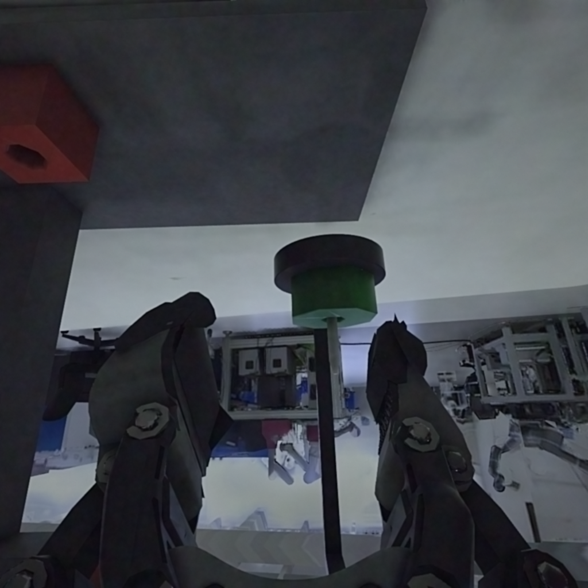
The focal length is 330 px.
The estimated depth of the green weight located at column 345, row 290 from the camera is 5.7 in.
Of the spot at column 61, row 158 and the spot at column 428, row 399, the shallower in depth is the spot at column 428, row 399.
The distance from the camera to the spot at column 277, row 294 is 17.5 in.
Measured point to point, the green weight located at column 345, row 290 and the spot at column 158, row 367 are 3.5 in apart.
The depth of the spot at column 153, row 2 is 4.6 in.
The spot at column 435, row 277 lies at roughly 15.5 in from the camera.
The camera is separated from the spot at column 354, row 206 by 8.9 in.
